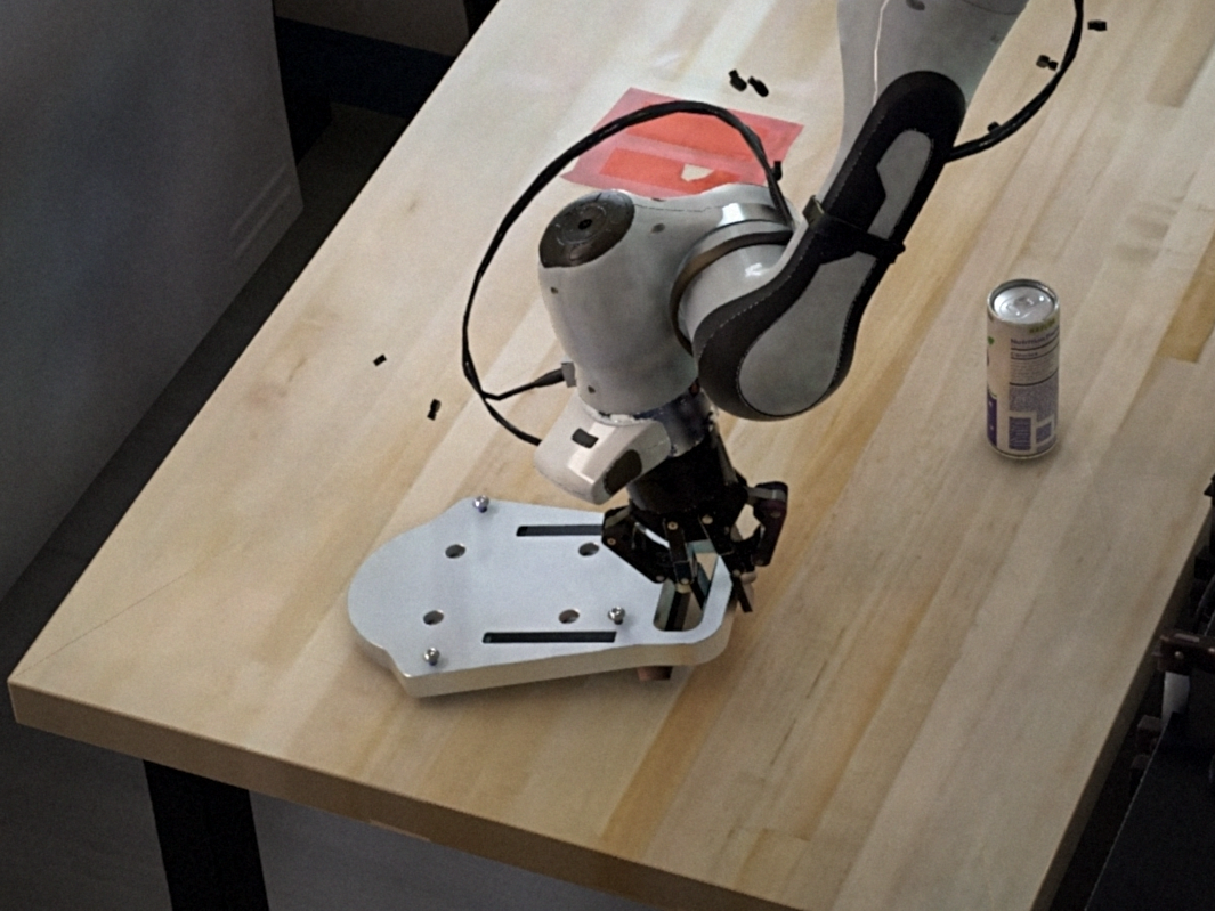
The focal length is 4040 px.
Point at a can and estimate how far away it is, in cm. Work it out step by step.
Location: (1035, 381)
Edges: (1022, 458), (1023, 278)
Span in pixels = sqrt((1023 - 1022)**2 + (458 - 278)**2) = 180 px
Real span ~ 13.8 cm
Distance = focal length * real span / span in pixels = 4040 * 13.8 / 180 = 309.7 cm
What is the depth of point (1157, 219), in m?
3.187
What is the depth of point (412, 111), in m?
4.515
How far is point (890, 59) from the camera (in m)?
2.506
